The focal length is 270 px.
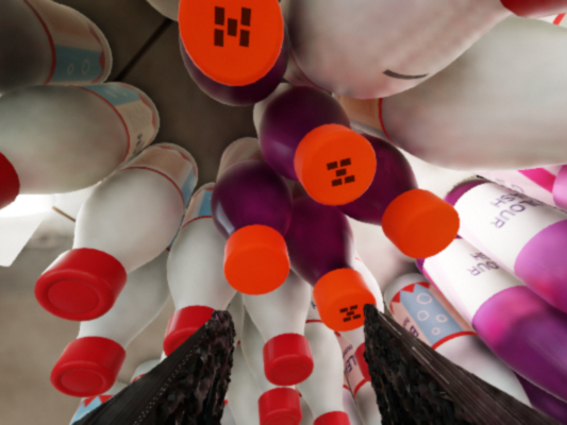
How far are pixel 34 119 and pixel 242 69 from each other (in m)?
0.098

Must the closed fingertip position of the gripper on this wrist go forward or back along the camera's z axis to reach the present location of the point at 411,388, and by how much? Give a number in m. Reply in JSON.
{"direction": "back", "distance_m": 0.037}

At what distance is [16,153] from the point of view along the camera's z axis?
0.101 m

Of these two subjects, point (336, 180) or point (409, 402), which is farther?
point (336, 180)

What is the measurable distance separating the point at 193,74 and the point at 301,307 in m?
0.149

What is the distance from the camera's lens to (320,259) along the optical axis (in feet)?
0.495

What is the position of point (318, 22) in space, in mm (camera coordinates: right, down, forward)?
(12, -65, 92)

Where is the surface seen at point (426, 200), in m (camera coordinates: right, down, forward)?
(0.061, -0.005, 0.115)

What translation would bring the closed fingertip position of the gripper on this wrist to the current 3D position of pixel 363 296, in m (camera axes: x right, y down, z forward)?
(0.034, 0.001, 0.032)

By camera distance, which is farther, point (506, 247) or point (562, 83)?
point (506, 247)

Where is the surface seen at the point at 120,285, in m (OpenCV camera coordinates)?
(-0.071, 0.032, 0.116)

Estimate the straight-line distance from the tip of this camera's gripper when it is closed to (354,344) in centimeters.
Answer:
11.6

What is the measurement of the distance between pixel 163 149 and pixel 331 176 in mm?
171

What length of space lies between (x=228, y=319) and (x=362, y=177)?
0.070 metres

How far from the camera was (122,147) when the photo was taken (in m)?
0.157

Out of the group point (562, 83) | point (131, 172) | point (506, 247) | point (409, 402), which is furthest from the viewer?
point (506, 247)

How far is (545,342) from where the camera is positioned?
0.679 ft

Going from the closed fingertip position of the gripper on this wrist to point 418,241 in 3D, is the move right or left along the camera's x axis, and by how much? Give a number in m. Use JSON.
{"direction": "right", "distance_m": 0.055}

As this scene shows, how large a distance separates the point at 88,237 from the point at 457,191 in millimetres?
334

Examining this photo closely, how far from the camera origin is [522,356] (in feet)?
0.707

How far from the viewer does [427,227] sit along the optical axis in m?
0.115

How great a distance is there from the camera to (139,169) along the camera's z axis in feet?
0.563

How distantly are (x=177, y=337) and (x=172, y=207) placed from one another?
2.97 inches

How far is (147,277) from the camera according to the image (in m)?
0.172

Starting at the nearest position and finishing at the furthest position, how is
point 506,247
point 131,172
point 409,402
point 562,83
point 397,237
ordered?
point 409,402, point 562,83, point 397,237, point 131,172, point 506,247

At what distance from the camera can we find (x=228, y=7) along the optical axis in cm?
7.1
